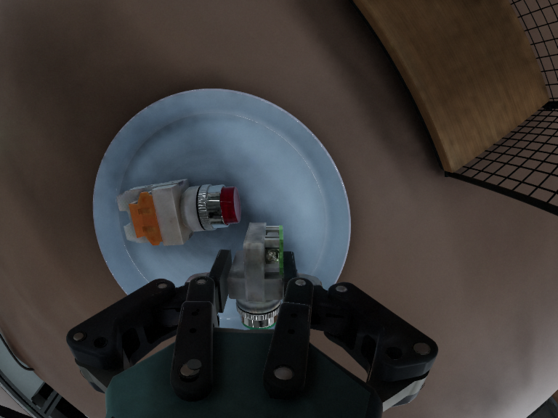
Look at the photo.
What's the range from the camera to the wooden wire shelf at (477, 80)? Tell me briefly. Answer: Roughly 13.1 cm.
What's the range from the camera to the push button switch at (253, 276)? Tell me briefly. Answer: Roughly 13.2 cm.
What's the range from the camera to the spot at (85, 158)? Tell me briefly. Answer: Roughly 16.8 cm.
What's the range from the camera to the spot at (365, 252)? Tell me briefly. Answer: Roughly 18.9 cm.
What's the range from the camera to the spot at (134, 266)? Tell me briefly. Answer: Roughly 18.6 cm.
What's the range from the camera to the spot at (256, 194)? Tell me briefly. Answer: Roughly 17.1 cm.
